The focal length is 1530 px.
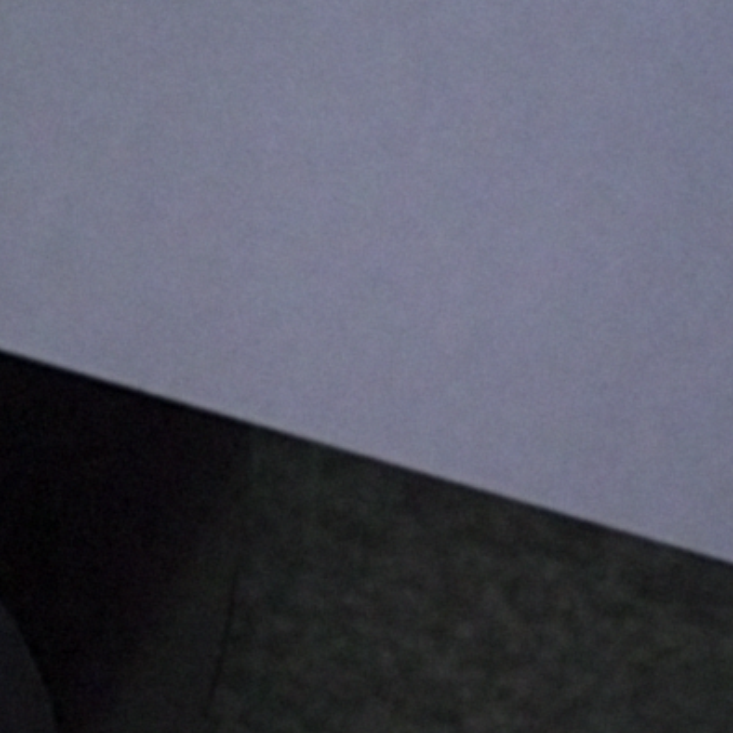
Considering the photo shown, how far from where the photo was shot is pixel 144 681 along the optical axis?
620mm

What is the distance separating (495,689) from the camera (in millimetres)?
955

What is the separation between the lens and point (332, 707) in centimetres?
97.9

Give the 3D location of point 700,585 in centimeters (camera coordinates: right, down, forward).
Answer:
(19.6, 12.9, 90.9)

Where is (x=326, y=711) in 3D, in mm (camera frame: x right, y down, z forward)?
(-26, 221, 981)

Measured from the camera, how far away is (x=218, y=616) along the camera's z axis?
0.79 meters

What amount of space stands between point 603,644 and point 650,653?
0.092ft

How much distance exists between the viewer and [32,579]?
0.52 metres

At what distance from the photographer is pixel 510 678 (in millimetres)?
950

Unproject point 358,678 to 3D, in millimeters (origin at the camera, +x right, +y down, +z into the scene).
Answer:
(-6, 197, 969)

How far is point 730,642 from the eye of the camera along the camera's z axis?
91.8 cm

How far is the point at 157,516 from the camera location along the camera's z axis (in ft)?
2.07

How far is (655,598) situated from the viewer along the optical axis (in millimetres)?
917
